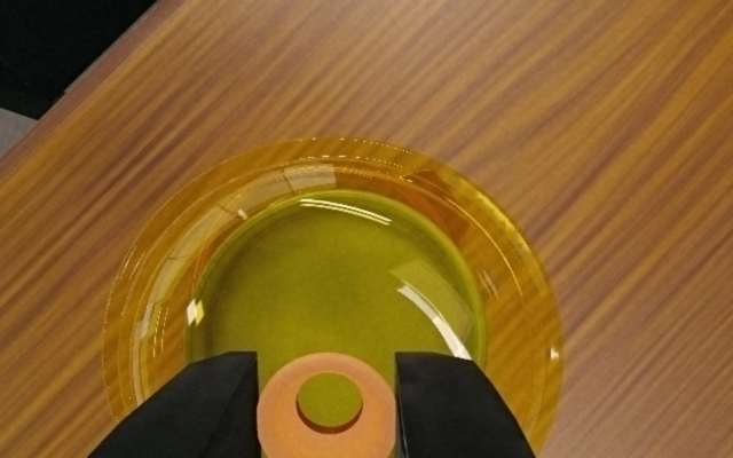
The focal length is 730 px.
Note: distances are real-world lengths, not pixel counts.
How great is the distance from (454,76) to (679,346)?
125 millimetres

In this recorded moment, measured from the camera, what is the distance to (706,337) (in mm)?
260

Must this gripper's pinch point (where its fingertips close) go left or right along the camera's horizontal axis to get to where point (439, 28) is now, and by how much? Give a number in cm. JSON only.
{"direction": "right", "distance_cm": 3.1}

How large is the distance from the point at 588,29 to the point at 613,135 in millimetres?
38

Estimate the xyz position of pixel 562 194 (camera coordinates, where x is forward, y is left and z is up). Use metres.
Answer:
(0.255, -0.069, 0.012)

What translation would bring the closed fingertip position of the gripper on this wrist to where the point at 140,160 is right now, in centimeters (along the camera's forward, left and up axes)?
(11.9, 6.9, 5.6)

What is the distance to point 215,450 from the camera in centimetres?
9.1

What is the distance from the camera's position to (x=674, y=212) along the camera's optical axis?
258 mm

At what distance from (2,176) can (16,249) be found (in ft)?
0.08

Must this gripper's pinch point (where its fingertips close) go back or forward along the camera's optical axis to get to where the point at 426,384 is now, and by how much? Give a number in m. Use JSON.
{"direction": "back", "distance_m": 0.018}

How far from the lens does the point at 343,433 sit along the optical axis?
0.412ft

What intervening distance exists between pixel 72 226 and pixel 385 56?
119mm

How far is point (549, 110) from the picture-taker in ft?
0.83

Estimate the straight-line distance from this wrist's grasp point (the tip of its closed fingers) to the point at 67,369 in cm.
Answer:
15.1

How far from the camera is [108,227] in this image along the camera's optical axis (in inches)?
9.58

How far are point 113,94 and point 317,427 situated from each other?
15.9 cm

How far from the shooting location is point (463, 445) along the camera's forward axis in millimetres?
90

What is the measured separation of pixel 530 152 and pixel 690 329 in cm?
8.5

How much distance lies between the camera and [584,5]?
254mm

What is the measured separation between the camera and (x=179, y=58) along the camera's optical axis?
244 mm

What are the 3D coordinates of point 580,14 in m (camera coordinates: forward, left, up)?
(0.254, -0.074, 0.075)

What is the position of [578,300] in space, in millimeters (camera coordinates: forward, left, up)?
(256, -75, -25)
